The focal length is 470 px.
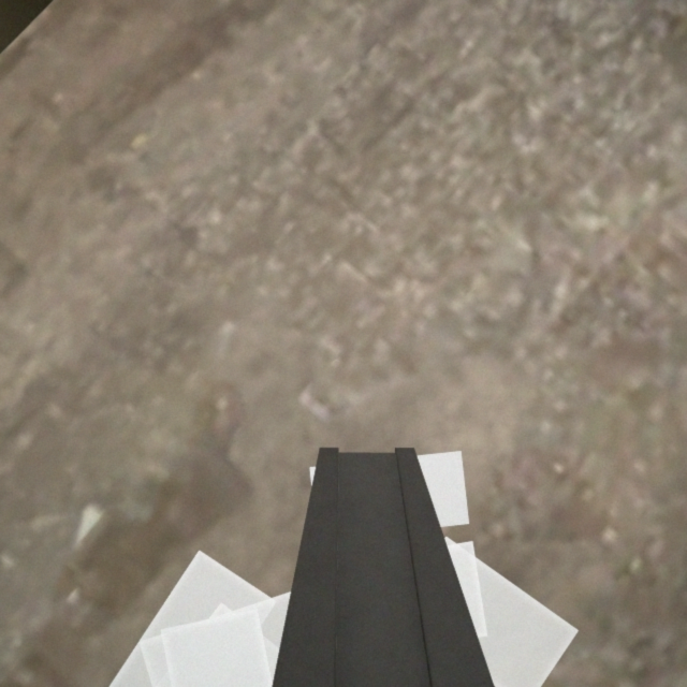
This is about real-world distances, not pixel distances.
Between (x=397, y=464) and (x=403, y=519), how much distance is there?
0.015 m

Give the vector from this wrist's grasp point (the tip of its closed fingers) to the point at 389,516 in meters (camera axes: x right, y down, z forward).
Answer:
(0.004, -0.001, -0.021)

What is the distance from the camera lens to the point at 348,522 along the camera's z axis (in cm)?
9.3

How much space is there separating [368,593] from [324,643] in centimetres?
1.1

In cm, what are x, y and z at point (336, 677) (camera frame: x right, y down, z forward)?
(-0.1, 4.8, 6.8)

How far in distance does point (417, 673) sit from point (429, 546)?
2.2 cm

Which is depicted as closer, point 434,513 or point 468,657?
point 468,657

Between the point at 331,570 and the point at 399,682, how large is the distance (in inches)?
0.80

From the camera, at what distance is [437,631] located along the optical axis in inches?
2.86

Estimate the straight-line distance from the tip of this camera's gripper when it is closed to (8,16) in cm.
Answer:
22.2

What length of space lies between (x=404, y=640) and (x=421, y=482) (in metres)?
0.034

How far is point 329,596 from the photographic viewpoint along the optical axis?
7.8 centimetres

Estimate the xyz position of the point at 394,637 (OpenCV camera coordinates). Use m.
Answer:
(0.008, 0.046, 0.073)

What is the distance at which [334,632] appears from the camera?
0.073 metres

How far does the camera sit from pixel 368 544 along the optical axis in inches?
3.48

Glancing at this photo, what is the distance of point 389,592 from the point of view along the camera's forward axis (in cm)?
8.0

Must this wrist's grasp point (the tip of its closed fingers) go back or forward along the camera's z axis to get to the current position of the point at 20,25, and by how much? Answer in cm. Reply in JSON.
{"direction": "forward", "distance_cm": 6.9}

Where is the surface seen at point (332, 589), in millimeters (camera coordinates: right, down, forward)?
(-2, 42, 79)

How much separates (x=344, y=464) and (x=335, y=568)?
1.11 inches

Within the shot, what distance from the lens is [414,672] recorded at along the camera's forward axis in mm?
68

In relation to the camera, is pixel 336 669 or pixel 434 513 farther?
pixel 434 513

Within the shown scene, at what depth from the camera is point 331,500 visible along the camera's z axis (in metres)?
0.097

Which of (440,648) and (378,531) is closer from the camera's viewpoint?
(440,648)

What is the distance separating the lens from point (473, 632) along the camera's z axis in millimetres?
73
